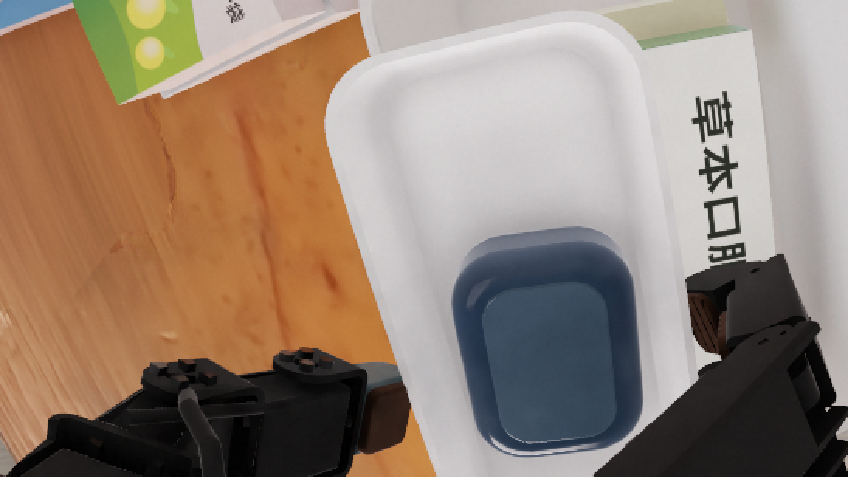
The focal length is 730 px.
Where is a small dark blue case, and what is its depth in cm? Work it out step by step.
Pixel: (538, 364)
Opposite edges: (460, 353), (638, 330)
Apparent span = √((638 - 460)² + (353 - 330)²) = 179 px
True span ≈ 4.7 cm
Depth = focal length × true span / apparent span = 730 × 4.7 / 179 = 19.2 cm
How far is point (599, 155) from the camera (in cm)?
19.3
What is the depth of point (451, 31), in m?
0.31
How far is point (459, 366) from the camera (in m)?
0.22
